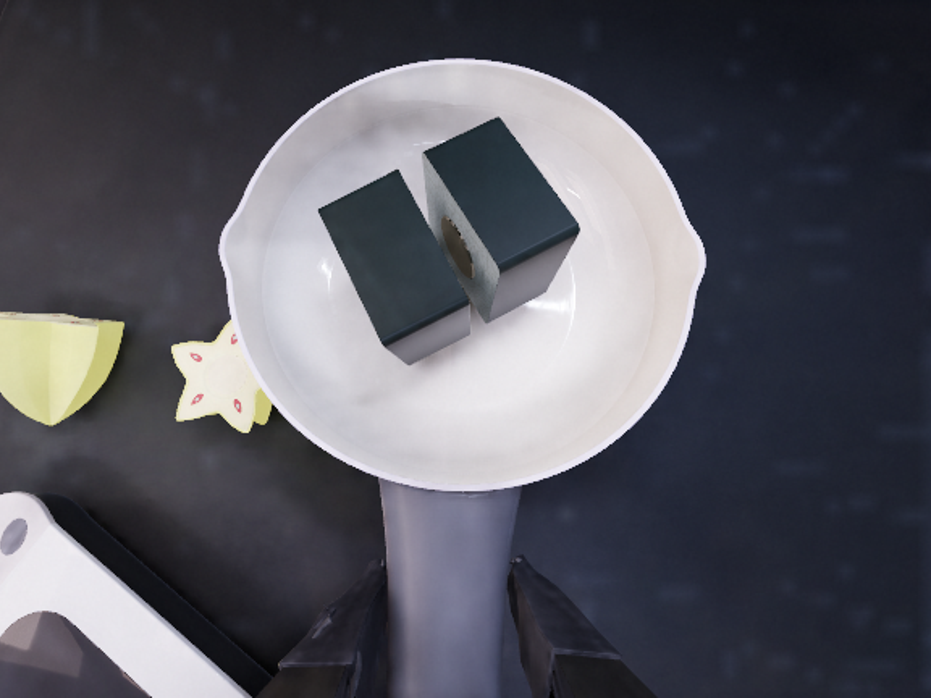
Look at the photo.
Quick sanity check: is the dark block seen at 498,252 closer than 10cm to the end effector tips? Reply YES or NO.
YES
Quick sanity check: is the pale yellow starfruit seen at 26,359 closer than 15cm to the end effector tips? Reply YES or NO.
NO
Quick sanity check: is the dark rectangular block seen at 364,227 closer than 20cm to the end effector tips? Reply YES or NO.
YES
